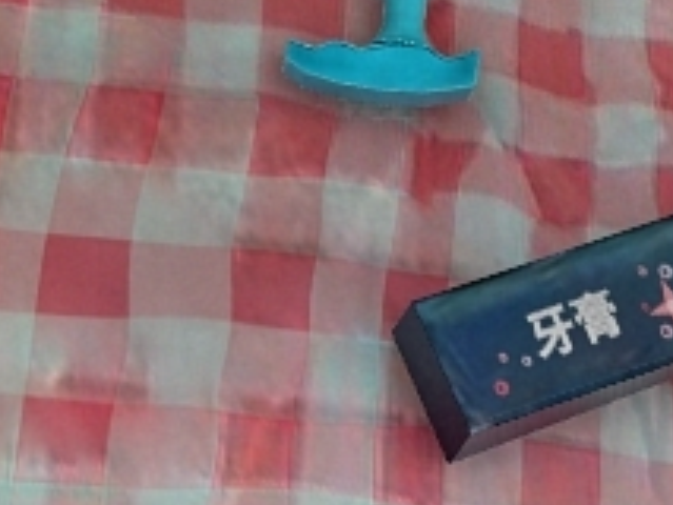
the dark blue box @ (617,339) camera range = 66 centimeters
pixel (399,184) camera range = 70 centimeters
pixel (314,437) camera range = 66 centimeters
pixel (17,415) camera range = 63 centimeters
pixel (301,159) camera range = 69 centimeters
